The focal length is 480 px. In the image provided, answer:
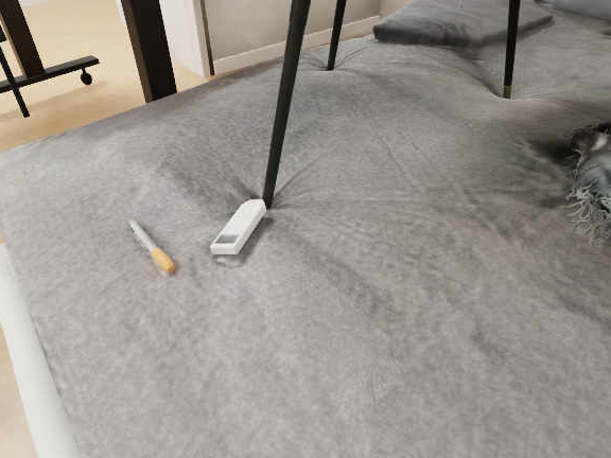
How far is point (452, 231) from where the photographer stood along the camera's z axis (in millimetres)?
724

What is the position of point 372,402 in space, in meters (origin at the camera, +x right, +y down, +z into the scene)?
(0.073, 0.188, 0.523)

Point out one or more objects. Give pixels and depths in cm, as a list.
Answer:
- white remote (228,242): 70.4 cm

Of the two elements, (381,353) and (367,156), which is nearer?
(381,353)

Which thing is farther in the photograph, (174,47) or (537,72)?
(174,47)

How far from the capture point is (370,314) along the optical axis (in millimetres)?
614

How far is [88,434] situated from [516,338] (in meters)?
0.499

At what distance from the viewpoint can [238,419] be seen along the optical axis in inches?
20.24

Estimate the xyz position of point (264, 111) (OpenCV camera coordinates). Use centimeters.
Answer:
(-8.9, -25.5, 104.1)

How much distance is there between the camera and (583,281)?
2.112ft

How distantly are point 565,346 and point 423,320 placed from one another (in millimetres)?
162

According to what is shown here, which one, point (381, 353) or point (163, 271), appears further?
point (163, 271)

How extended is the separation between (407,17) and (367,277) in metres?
1.020

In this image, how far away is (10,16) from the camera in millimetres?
1895

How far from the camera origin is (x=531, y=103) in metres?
1.081

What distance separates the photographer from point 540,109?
3.408 feet

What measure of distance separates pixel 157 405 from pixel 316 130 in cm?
63.1

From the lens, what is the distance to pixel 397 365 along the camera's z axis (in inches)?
21.91
